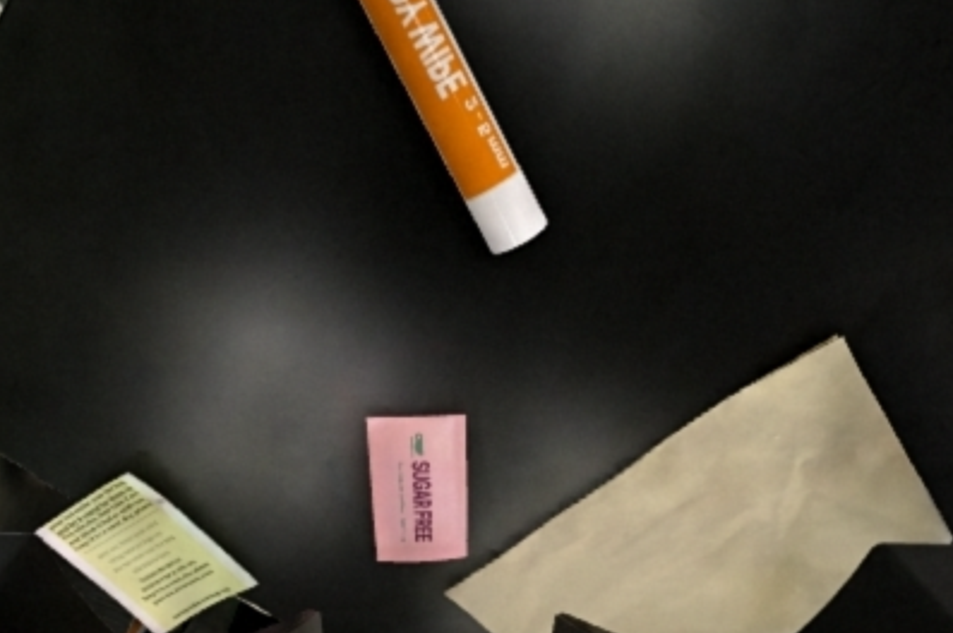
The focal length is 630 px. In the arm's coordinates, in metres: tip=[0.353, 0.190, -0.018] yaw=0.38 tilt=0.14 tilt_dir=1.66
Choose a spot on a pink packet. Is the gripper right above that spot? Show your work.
Pink packet: pixel (406, 463)
Spot straight below the gripper: (427, 470)
Gap right in the image ≈ -0.007 m
Gap up in the image ≈ 0.003 m
Image right, in the arm's axes = (cos(yaw), sin(yaw)) = (cos(0.38), sin(0.38)) = (0.929, 0.371)
Image up, in the arm's axes = (-sin(yaw), cos(yaw)) = (-0.371, 0.929)
Move = gap right * image right + gap up * image up = -0.007 * (0.929, 0.371) + 0.003 * (-0.371, 0.929) = (-0.008, 0.000) m
Goal = tip + move = (0.353, 0.190) + (-0.008, 0.000) = (0.345, 0.190) m
Distance to move = sqrt((-0.008)^2 + 0.000^2) = 0.008 m
Lined up (within 0.02 m)? 0.008 < 0.02, so yes
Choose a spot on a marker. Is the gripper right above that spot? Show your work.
Marker: pixel (409, 10)
Spot straight below the gripper: (427, 470)
Gap right in the image ≈ -0.006 m
Gap up in the image ≈ 0.139 m
Image right, in the arm's axes = (cos(yaw), sin(yaw)) = (cos(0.38), sin(0.38)) = (0.929, 0.371)
Image up, in the arm's axes = (-sin(yaw), cos(yaw)) = (-0.371, 0.929)
Move = gap right * image right + gap up * image up = -0.006 * (0.929, 0.371) + 0.139 * (-0.371, 0.929) = (-0.057, 0.127) m
Goal = tip + move = (0.353, 0.190) + (-0.057, 0.127) = (0.296, 0.317) m
Distance to move = sqrt((-0.057)^2 + 0.127^2) = 0.139 m
Lined up (within 0.02 m)? 0.139 >= 0.02, so no
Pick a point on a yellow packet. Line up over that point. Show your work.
Yellow packet: pixel (121, 514)
Spot straight below the gripper: (427, 470)
Gap right in the image ≈ -0.110 m
Gap up in the image ≈ -0.016 m
Image right, in the arm's axes = (cos(yaw), sin(yaw)) = (cos(0.38), sin(0.38)) = (0.929, 0.371)
Image up, in the arm's axes = (-sin(yaw), cos(yaw)) = (-0.371, 0.929)
Move = gap right * image right + gap up * image up = -0.110 * (0.929, 0.371) + (-0.016) * (-0.371, 0.929) = (-0.096, -0.056) m
Goal = tip + move = (0.353, 0.190) + (-0.096, -0.056) = (0.257, 0.134) m
Distance to move = sqrt((-0.096)^2 + (-0.056)^2) = 0.111 m
Already lined up (within 0.02 m)? 0.111 >= 0.02, so no
